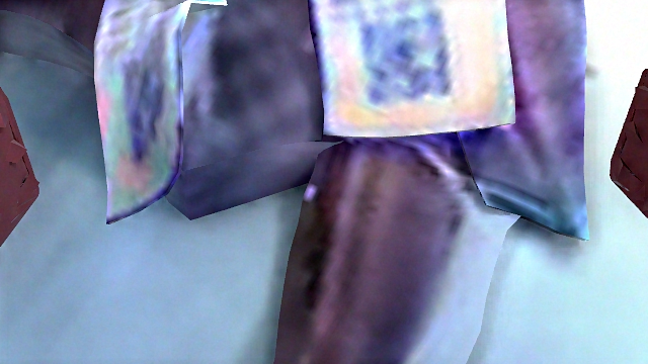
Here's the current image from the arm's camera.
Q: What is the distance between the camera and point (147, 10)? (in inches) Round it.
A: ~3 inches.
Q: how far away is point (573, 52) from point (147, 10)
(in inches) Round it.
A: ~3 inches.
Q: Please report the distance between the lens and point (462, 9). (in inches) Round it.
A: ~4 inches.
Q: Depth of point (556, 256) from the viewer? (in inches) Round it.
A: ~4 inches.
Q: Tell me if point (342, 299) is nearer to the camera than 9 inches. Reply YES or NO.
A: YES.
Q: What's the range from the camera to point (103, 122)? (in inches) Round it.
A: ~3 inches.
